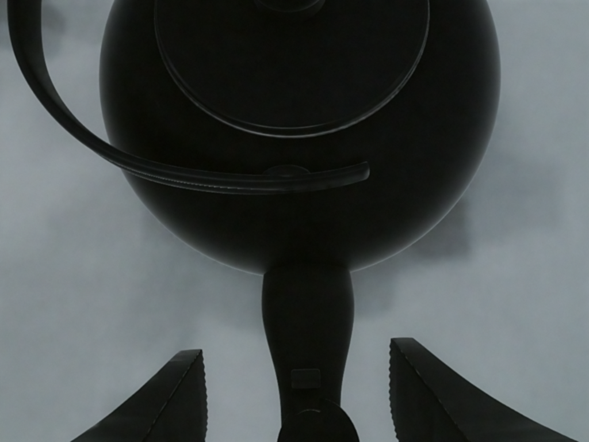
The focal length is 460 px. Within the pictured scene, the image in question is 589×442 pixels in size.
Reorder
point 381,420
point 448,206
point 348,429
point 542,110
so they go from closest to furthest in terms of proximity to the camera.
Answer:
1. point 348,429
2. point 448,206
3. point 381,420
4. point 542,110

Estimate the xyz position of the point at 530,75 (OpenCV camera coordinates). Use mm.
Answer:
(108, -67, 210)

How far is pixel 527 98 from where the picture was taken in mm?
208

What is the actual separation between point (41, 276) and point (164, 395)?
133 millimetres

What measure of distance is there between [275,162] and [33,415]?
0.15 m

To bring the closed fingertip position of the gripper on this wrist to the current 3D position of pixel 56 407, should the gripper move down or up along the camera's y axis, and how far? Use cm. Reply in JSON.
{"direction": "down", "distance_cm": 3.5}

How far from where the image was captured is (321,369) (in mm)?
115

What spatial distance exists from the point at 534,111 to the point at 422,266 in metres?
0.09

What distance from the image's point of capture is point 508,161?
20.2cm

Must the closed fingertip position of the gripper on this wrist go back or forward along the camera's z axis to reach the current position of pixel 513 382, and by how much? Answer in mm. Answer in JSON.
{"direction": "forward", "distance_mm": 61}

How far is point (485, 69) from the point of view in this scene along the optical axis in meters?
0.13

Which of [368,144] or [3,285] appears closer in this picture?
[368,144]

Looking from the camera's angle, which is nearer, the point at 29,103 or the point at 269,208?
the point at 269,208

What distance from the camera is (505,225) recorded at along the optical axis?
196 mm

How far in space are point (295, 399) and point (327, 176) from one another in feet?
0.17

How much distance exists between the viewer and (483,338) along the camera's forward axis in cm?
18.7

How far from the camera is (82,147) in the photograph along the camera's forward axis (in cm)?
20.8

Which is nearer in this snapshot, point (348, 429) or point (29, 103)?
point (348, 429)

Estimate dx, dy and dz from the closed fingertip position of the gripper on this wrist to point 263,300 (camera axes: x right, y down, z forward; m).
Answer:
(-0.010, -0.017, 0.014)

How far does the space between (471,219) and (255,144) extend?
12.0cm

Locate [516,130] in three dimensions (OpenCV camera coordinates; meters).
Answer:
(0.100, -0.041, 0.205)

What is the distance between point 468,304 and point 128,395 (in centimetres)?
14.4

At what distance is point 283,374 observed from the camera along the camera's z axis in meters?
0.12

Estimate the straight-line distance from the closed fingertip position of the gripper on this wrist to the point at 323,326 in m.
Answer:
0.01

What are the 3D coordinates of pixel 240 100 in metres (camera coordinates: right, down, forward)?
(-0.013, -0.030, 0.113)

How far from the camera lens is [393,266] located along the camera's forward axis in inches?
7.63

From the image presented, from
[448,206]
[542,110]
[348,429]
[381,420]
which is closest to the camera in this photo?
[348,429]
